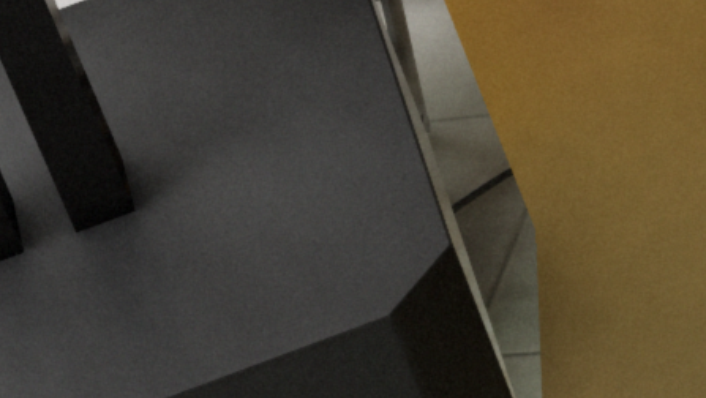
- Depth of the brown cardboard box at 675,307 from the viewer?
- Depth: 4.24 m.
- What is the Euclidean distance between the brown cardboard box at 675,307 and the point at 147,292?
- I'd say 0.41 m.
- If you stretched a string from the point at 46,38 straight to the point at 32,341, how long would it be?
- I get 0.24 m.
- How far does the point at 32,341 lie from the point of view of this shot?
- About 4.30 m from the camera.
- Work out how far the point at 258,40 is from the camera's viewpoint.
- The camera is 4.55 m from the point at 258,40.
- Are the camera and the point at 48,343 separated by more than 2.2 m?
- yes
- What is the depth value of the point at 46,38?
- Somewhere near 4.30 m.
